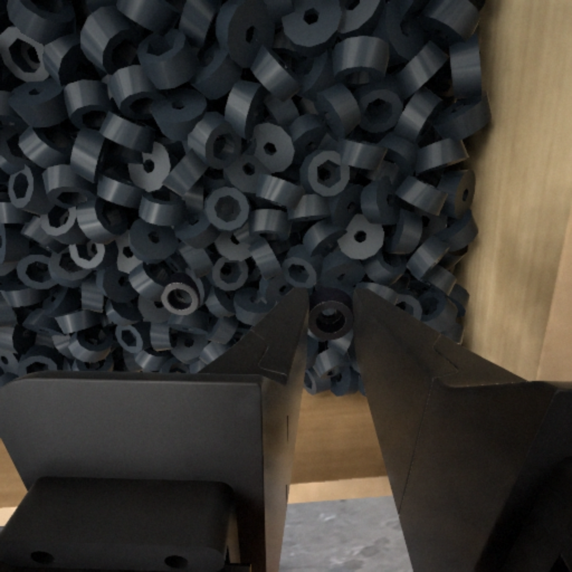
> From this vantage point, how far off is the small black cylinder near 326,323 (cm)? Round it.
11
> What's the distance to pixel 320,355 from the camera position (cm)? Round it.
14
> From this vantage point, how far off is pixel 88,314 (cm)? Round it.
14
